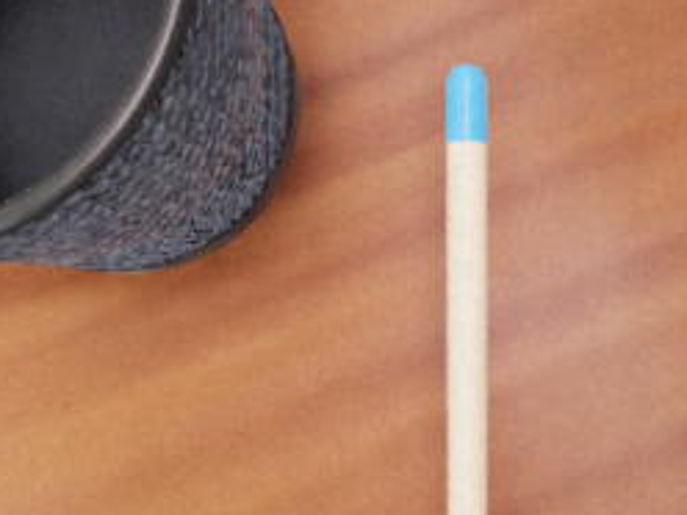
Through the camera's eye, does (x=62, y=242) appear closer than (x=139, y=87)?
No

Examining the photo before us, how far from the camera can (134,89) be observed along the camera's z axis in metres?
0.13

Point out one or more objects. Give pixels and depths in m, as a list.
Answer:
- blue capped pen (469, 411): 0.166 m
- black mesh pen holder (90, 42): 0.230 m

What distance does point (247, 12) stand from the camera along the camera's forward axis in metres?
0.17

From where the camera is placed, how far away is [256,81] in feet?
0.59

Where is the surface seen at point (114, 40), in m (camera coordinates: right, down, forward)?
(-0.053, -0.051, 0.229)

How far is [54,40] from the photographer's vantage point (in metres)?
0.23

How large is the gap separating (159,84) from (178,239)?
0.231 ft

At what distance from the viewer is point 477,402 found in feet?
0.55

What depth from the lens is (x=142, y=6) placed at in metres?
0.23

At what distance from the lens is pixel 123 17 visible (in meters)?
0.23

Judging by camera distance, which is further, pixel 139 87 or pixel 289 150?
pixel 289 150

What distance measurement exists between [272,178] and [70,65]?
0.06 meters

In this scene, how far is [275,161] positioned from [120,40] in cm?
5.1

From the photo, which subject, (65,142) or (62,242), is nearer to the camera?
(62,242)

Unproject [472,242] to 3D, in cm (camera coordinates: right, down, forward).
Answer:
(2.4, -0.3, 16.8)

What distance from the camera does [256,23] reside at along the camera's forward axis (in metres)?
0.17

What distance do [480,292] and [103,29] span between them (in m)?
0.12
